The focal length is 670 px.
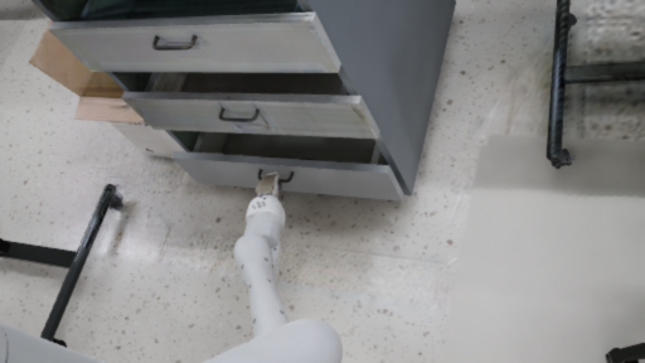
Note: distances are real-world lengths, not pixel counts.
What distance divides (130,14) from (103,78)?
1.760ft

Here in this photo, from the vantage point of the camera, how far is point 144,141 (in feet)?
6.772

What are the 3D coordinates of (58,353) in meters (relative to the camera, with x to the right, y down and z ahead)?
(-0.367, 0.239, 0.924)

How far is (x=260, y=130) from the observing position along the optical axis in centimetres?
151.4

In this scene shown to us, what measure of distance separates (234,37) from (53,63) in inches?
33.81

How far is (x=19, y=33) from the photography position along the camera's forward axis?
2754 mm

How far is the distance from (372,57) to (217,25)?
341 mm

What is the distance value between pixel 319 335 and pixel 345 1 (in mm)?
606

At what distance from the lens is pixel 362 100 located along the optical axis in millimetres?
1312

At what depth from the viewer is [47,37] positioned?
1.814 meters

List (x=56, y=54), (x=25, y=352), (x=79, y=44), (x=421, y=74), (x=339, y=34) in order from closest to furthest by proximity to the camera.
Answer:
(x=25, y=352) → (x=339, y=34) → (x=79, y=44) → (x=421, y=74) → (x=56, y=54)

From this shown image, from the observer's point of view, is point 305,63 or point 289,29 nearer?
point 289,29

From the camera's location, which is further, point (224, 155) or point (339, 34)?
point (224, 155)

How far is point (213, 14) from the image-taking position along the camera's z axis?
138.1cm

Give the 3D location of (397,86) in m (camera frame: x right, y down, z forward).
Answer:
(0.170, -0.216, 1.509)

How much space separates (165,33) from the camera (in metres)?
1.253

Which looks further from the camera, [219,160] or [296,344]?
[219,160]

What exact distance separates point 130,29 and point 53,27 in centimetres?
19.8

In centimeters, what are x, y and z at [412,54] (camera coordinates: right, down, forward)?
(21.5, -30.3, 159.1)

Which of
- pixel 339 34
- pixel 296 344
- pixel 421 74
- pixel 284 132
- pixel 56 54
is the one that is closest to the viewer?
pixel 296 344

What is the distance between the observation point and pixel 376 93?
1.395 metres

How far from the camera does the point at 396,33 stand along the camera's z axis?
148.0 centimetres

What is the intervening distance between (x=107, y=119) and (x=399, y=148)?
0.822 meters
